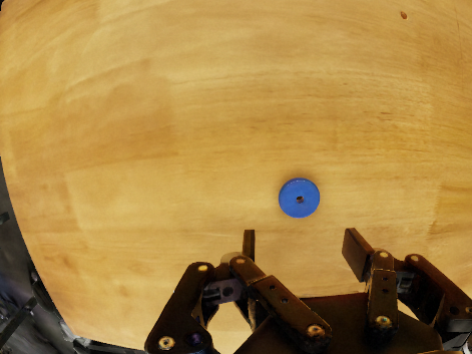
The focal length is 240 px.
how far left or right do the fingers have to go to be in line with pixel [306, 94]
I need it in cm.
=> right: 1.3 cm
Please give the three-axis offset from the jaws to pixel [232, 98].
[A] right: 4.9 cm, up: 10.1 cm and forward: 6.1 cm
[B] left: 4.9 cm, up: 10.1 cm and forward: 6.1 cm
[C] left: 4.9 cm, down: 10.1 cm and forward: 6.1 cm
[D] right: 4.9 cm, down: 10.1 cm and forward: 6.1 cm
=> B
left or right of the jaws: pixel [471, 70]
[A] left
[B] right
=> B
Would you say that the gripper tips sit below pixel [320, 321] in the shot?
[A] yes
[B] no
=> B
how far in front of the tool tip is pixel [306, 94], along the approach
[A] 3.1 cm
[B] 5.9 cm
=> B
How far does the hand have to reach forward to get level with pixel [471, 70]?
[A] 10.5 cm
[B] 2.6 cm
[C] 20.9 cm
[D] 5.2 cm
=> D
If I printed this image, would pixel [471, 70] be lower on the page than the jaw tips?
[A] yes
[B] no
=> B
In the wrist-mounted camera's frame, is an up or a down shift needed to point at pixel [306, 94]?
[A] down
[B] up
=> B
